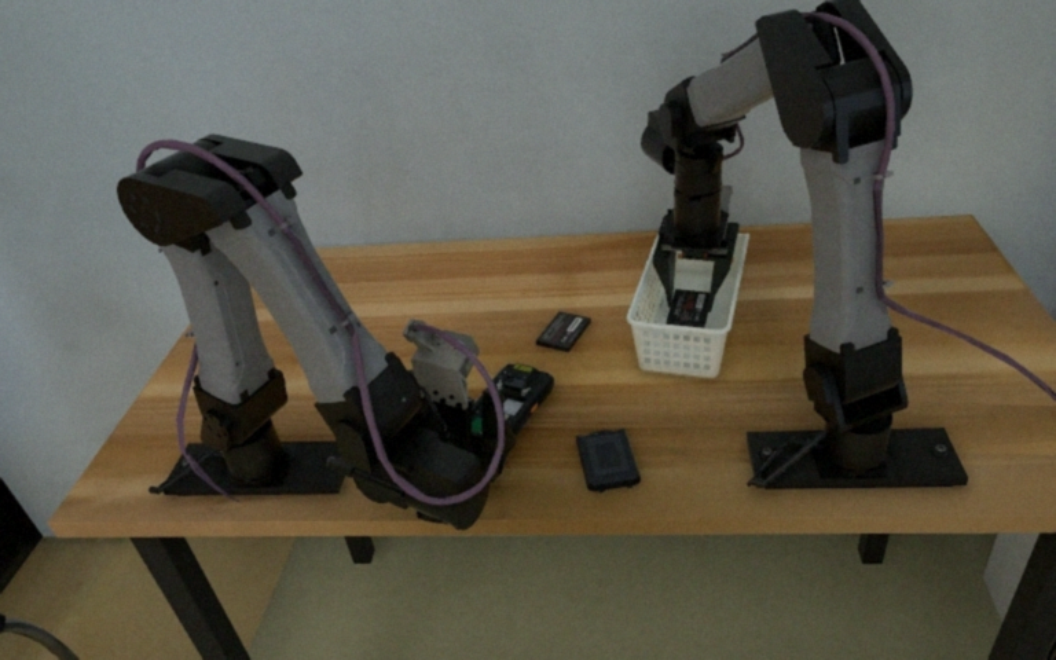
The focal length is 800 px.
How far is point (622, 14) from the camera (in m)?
1.111
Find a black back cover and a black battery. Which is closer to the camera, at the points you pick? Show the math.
Black back cover: pixel (601, 454), depth: about 89.6 cm
Black battery: pixel (571, 325), depth: about 110.2 cm
Compare the depths: 89.6 < 110.2
Answer: black back cover
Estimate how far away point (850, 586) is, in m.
1.580
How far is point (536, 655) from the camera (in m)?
1.528
